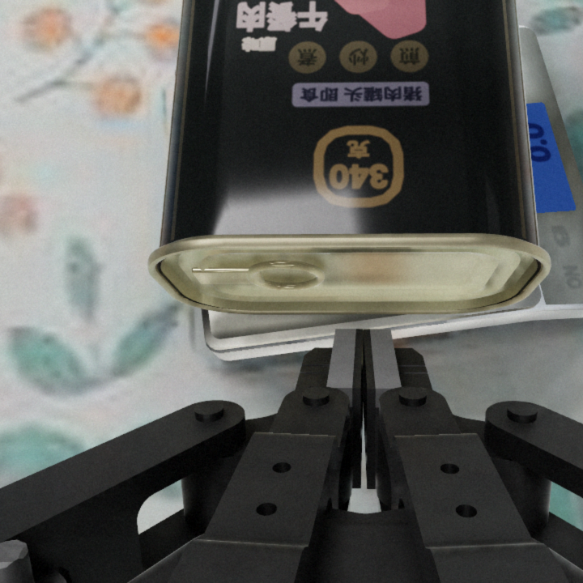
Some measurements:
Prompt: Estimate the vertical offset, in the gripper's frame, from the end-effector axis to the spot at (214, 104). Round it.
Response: Move 6 cm up.

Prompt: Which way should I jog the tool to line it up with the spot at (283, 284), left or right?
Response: Pretty sure it's left.

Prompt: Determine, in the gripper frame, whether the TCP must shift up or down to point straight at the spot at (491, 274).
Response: The gripper should go up.

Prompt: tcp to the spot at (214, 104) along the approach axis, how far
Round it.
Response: About 1 cm.

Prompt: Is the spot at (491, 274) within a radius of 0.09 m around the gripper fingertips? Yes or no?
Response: Yes.

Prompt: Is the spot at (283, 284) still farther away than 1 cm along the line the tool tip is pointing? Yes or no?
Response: Yes.

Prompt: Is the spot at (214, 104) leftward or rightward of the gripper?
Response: Left, judging by the image.

